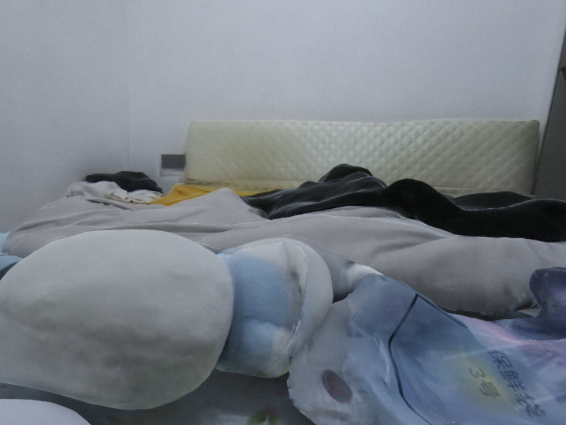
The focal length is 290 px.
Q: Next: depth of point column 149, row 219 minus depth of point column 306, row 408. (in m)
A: About 0.459 m.
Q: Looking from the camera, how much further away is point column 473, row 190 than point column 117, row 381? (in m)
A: My estimate is 1.258 m.
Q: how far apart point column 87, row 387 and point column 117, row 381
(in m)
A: It comes to 0.012 m.
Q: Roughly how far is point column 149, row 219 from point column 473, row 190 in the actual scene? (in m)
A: Approximately 1.358 m.
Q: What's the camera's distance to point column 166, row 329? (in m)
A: Estimated at 0.115 m.
